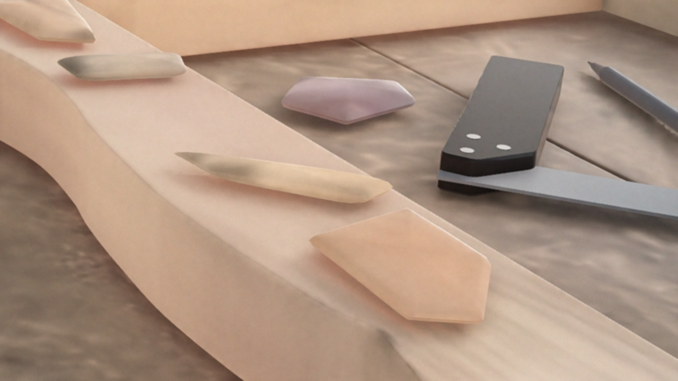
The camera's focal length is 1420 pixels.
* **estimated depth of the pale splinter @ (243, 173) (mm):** 357
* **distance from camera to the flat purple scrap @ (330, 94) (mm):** 526
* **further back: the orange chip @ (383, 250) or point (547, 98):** point (547, 98)
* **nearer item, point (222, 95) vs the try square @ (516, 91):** point (222, 95)
